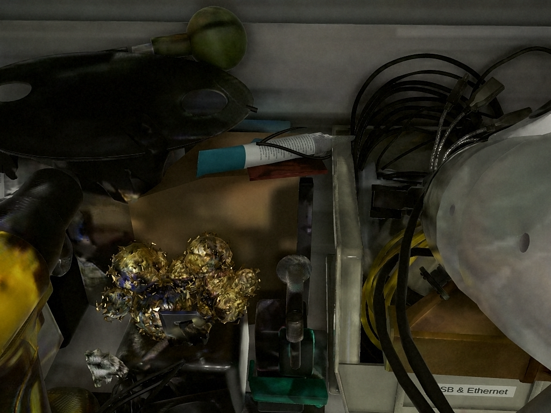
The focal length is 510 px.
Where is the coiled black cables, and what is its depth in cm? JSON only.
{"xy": [364, 116], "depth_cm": 50.7}
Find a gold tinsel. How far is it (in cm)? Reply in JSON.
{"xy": [167, 305], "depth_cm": 40.2}
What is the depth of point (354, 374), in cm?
38.9
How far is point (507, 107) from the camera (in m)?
0.533
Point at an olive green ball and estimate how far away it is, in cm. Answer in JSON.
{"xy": [206, 38], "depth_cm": 46.4}
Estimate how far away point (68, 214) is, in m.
0.359
